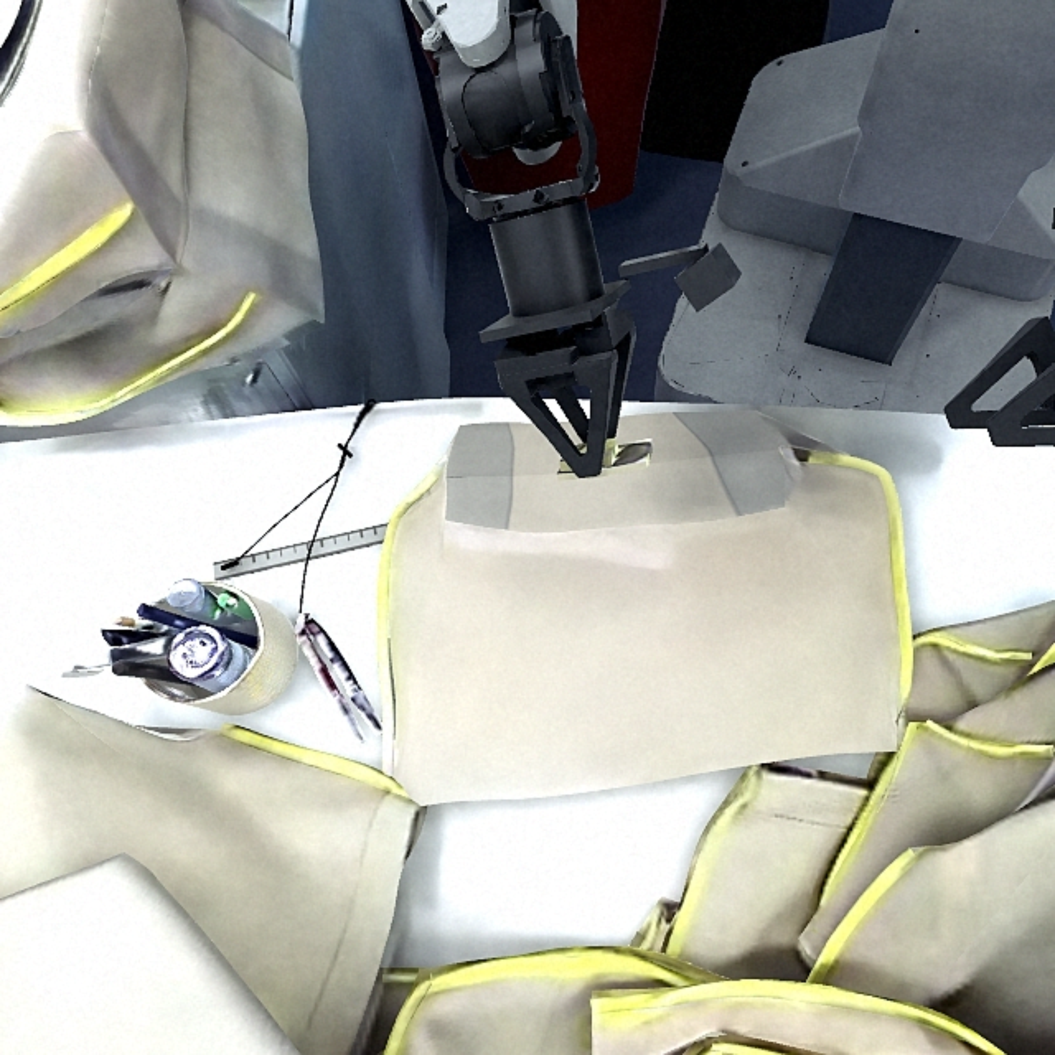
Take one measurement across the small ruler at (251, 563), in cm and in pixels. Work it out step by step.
True size ~ 7.8 cm
Opposite edges: (214, 572), (307, 550)
Size in the image = sqrt((307 - 214)**2 + (572 - 550)**2) = 96 px
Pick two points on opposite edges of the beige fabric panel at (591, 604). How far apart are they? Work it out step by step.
True size ~ 39.8 cm
Opposite edges: (377, 619), (906, 583)
Size in the image = sqrt((906 - 377)**2 + (619 - 583)**2) = 530 px
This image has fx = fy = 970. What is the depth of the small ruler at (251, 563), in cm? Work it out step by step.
Depth = focal length * true size / size in the image = 970 * 7.8 / 96 = 78.8 cm
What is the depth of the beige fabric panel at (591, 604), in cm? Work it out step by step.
Depth = focal length * true size / size in the image = 970 * 39.8 / 530 = 72.8 cm
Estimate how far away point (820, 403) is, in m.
1.333
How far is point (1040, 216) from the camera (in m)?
1.231
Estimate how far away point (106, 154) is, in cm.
51.6
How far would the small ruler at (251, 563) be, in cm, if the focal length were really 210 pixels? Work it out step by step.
Depth = focal length * true size / size in the image = 210 * 7.8 / 96 = 17.1 cm
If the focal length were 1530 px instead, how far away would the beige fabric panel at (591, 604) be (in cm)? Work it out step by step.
Depth = focal length * true size / size in the image = 1530 * 39.8 / 530 = 114.9 cm
